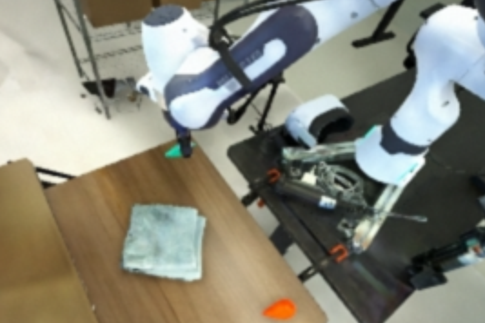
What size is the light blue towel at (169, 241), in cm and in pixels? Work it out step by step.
Physical size: about 17.4 cm
Endpoints: (127, 235), (201, 246)
Size in pixels = sqrt((201 - 127)^2 + (246 - 235)^2) = 75 px
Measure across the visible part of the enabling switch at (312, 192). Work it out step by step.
Physical size: about 25.4 cm
Endpoints: (277, 182), (374, 211)
Size in pixels = sqrt((374 - 277)^2 + (211 - 182)^2) = 101 px
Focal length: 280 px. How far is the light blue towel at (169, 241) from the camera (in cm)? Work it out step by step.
Depth = focal length * physical size / size in pixels = 280 * 17.4 / 75 = 65.0 cm
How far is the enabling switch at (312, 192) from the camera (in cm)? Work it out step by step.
Depth = focal length * physical size / size in pixels = 280 * 25.4 / 101 = 70.4 cm
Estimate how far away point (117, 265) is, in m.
0.622
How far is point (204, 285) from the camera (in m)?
0.627
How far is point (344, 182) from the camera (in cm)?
81.6
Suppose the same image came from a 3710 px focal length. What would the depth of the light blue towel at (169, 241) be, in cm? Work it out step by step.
Depth = focal length * physical size / size in pixels = 3710 * 17.4 / 75 = 860.7 cm
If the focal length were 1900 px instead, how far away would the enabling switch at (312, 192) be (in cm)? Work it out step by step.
Depth = focal length * physical size / size in pixels = 1900 * 25.4 / 101 = 477.8 cm
